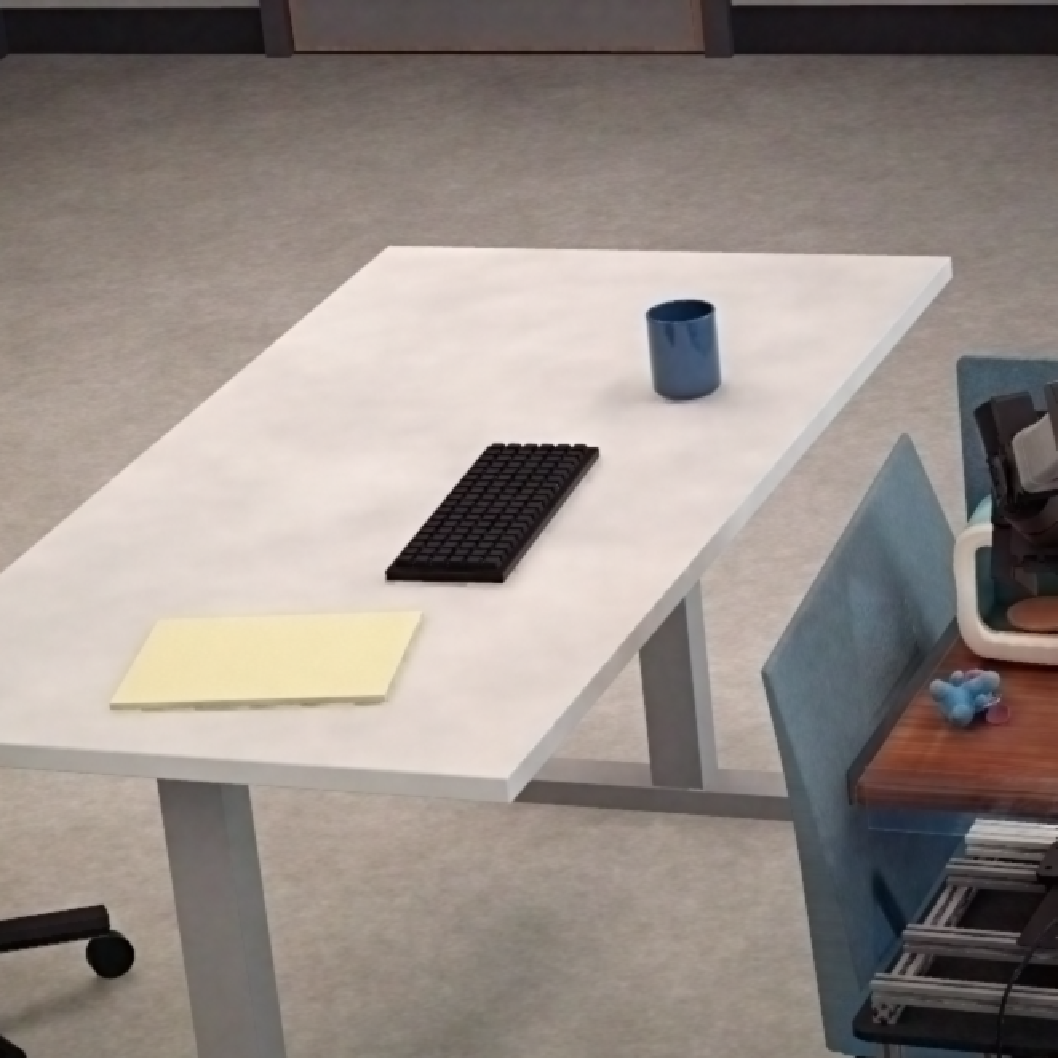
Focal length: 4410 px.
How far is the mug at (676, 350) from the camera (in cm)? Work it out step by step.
Physical size ≈ 8.0 cm
Opposite edges: (649, 353), (719, 346)
Size in the image = √((719 − 649)² + (353 − 346)²) = 70 px
Depth = focal length × physical size ÷ size in the image = 4410 × 8.0 ÷ 70 = 504.0 cm
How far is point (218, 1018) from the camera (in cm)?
446.2
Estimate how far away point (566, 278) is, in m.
5.47
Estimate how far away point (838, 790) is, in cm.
420.2
